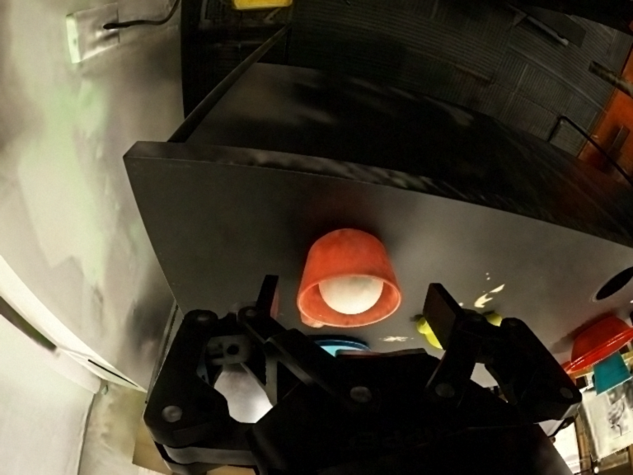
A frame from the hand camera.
How much distance separates the camera from point (267, 404)?
A. 336 millimeters
B. 175 millimeters
A.
Is the round red dish at pixel (615, 328) more than 130 millimeters from where the picture was taken?
A. No
B. Yes
B.
Please compare point (550, 126) and the red cup at pixel (322, 260) and say which is nearer to the camera.
A. point (550, 126)
B. the red cup at pixel (322, 260)
B.
Could you estimate how far point (232, 270) is from the camera?
A. 418 millimeters
B. 209 millimeters
C. 104 millimeters
B.
camera to point (142, 204) distance pls
A. 351 millimeters
B. 161 millimeters
B.
